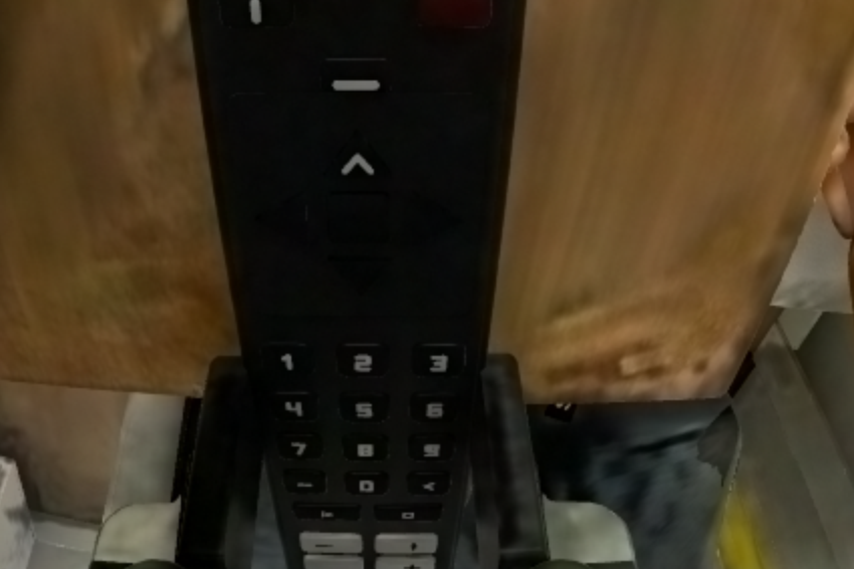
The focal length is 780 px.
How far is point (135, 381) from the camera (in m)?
0.218
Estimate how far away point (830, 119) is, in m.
0.170
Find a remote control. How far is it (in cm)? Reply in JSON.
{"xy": [362, 413], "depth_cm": 11.8}
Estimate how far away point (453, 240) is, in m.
0.099
